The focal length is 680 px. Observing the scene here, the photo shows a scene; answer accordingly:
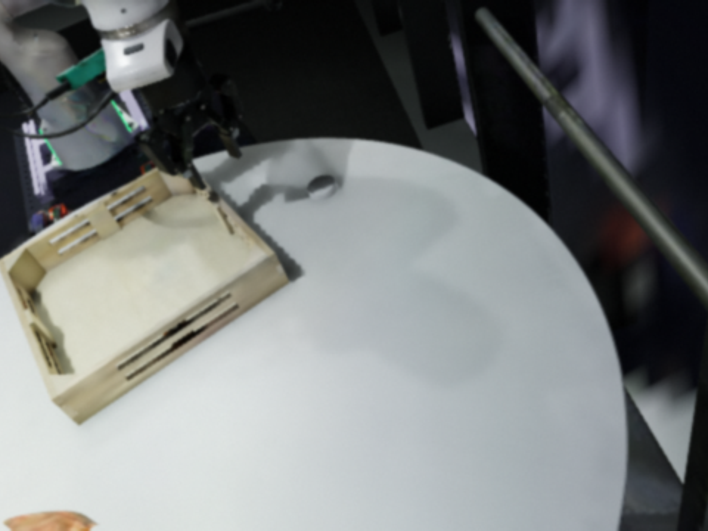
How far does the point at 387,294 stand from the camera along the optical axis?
77.1 cm

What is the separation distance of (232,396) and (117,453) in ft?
0.431

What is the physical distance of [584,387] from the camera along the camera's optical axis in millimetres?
625

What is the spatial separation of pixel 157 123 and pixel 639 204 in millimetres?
668

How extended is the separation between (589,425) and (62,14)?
5.875ft

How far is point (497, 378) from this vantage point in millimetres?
657

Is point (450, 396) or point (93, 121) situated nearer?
point (450, 396)

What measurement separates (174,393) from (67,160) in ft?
2.481

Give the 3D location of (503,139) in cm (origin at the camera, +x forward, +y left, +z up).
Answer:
(177.9, -39.6, 33.3)

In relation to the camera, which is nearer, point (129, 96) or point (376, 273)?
point (376, 273)

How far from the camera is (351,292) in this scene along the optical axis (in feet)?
2.582

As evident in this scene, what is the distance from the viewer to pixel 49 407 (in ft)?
2.591

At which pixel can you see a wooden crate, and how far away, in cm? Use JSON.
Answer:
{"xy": [124, 304], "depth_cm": 87.4}

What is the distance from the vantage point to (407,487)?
0.605 metres

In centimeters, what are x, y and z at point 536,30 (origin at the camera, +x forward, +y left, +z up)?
(158.4, -42.9, 55.4)

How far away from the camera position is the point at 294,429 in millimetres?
679

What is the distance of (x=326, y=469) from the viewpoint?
63.9cm

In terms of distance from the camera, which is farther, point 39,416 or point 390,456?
point 39,416
